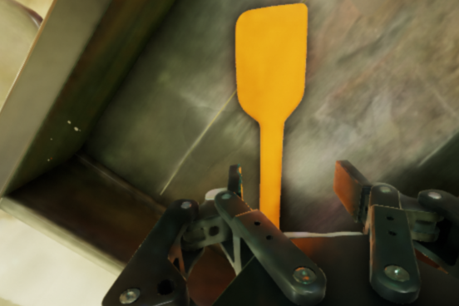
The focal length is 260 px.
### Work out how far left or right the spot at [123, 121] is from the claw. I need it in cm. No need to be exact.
left 14 cm

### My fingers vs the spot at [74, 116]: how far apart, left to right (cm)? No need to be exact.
left 15 cm

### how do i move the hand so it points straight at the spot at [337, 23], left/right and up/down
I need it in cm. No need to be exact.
right 5 cm / up 9 cm

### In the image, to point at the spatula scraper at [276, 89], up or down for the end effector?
up

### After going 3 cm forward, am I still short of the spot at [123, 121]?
yes

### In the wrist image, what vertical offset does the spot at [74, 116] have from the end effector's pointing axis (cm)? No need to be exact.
up 3 cm

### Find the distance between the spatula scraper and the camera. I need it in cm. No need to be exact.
~21 cm

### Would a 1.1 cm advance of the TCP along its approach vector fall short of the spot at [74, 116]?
yes

